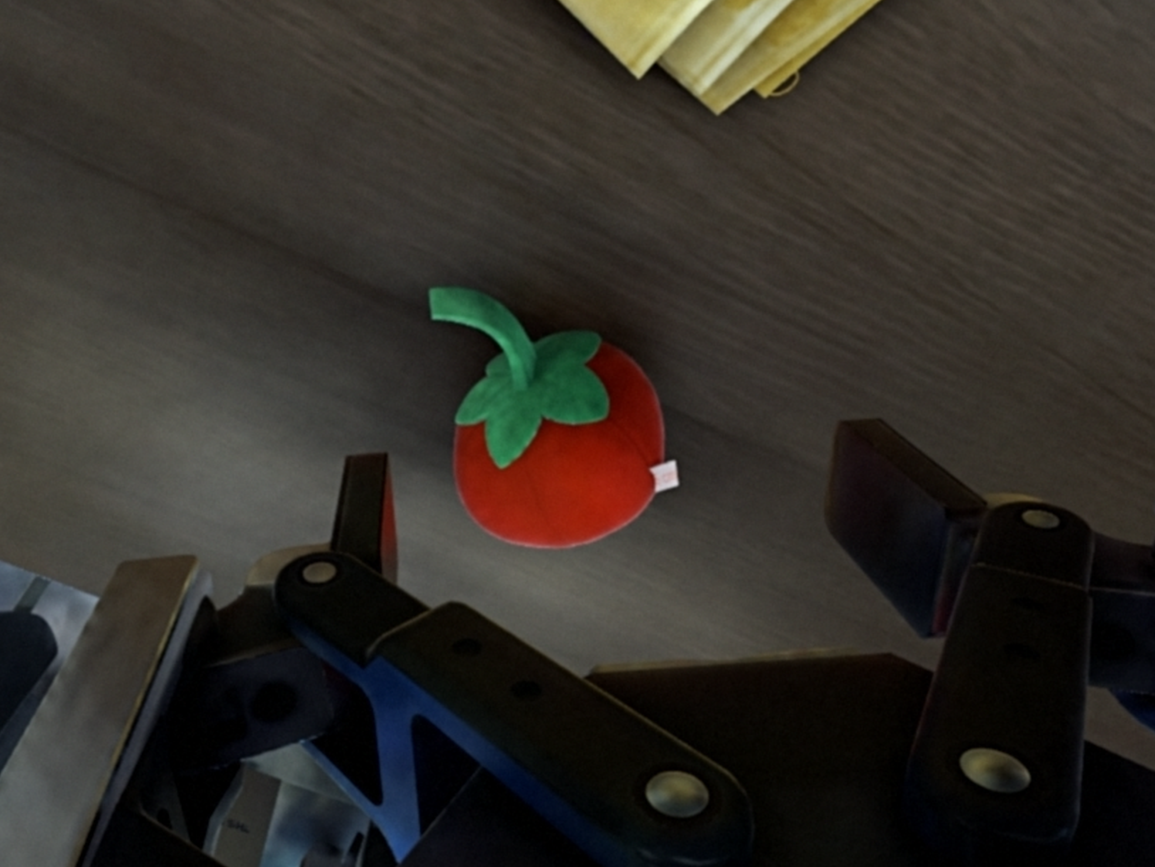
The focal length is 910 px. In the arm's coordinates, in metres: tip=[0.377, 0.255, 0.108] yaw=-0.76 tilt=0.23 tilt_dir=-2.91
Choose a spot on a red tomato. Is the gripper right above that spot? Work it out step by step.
Red tomato: at (590, 432)
Going straight down, the gripper lands at: (583, 291)
Gap right in the picture: about 0.000 m
Gap up in the picture: about -0.015 m
Picture right, in the arm's axes = (cos(yaw), sin(yaw)) = (cos(-0.76), sin(-0.76)) = (0.725, -0.689)
Picture up, in the arm's axes = (-sin(yaw), cos(yaw)) = (0.689, 0.725)
Move = gap right * picture right + gap up * picture up = 0.000 * (0.725, -0.689) + (-0.015) * (0.689, 0.725) = (-0.010, -0.011) m
New position = tip + move = (0.377, 0.255) + (-0.010, -0.011) = (0.367, 0.244) m
Distance to move = sqrt((-0.010)^2 + (-0.011)^2) = 0.015 m
Lined up (within 0.02 m)? 0.015 < 0.02, so yes
